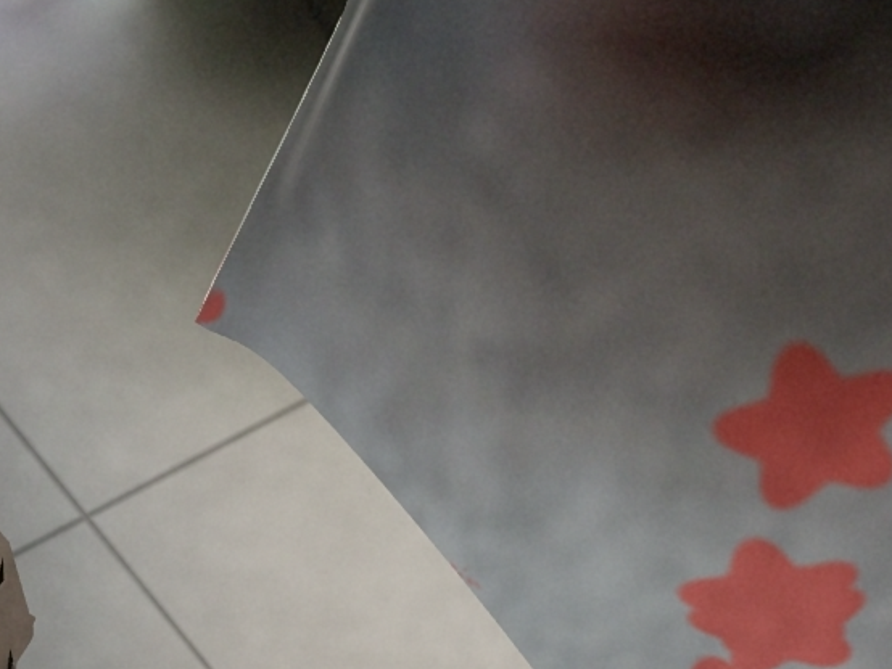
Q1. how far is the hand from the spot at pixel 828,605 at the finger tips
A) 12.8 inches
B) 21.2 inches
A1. A

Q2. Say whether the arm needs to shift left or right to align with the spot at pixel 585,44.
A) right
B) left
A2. A

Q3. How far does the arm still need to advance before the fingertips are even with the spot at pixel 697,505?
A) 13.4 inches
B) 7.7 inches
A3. B

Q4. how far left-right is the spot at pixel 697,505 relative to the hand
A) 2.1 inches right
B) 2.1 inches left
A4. A

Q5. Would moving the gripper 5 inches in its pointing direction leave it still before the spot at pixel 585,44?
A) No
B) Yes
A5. B

